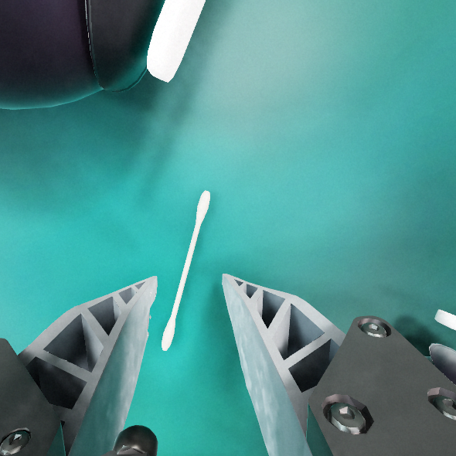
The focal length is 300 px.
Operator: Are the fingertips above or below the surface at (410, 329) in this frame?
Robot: above
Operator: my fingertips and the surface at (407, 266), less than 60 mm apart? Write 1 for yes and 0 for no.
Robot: 0
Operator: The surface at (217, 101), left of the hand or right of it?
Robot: right
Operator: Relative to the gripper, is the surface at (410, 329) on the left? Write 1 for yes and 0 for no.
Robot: 0
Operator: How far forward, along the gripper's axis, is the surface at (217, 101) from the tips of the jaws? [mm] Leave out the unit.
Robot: 25
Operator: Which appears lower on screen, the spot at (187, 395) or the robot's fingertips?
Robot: the spot at (187, 395)
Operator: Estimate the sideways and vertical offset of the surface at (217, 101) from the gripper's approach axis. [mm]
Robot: 13 to the right / 69 up
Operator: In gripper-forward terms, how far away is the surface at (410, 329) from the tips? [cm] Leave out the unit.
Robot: 0.7
